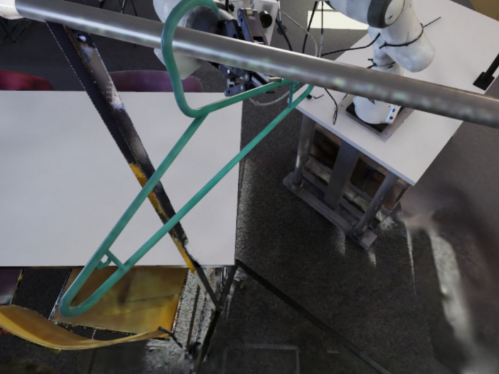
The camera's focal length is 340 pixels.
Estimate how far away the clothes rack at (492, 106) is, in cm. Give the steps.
True size ≈ 2.4 cm
Edges: (384, 101), (390, 73)
Size in pixels = √((390 - 384)² + (101 - 73)²) = 29 px
Depth = focal length · true size / size in pixels = 340 · 2.4 / 29 = 28.1 cm
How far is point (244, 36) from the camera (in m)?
0.435
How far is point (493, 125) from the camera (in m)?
0.283
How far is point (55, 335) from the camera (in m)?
1.032
